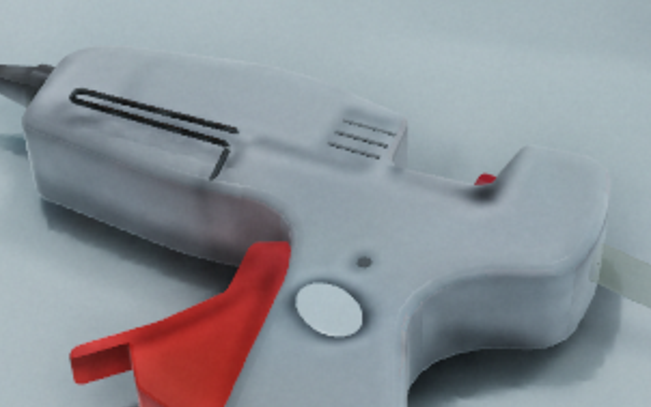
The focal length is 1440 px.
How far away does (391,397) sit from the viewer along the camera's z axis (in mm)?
226

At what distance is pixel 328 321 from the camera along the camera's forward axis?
0.779 feet

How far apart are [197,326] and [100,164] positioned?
0.148 ft

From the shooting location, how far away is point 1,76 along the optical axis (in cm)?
29.9

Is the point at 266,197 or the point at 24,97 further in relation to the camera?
the point at 24,97

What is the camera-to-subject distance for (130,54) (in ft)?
0.97

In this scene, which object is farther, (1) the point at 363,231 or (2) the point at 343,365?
(1) the point at 363,231

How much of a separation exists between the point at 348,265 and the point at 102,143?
5.7cm

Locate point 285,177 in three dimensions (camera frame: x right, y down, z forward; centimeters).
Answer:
(-0.7, -0.5, 26.5)

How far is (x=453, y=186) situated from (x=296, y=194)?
0.03m

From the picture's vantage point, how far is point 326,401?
0.738 ft

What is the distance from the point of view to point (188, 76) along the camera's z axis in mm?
289

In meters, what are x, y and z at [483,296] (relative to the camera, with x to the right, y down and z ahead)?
(0.027, 0.016, 0.249)

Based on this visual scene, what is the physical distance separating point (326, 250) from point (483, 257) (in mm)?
27

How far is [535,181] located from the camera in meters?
0.26

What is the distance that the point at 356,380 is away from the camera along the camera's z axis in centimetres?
22.8

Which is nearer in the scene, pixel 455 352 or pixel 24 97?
pixel 455 352
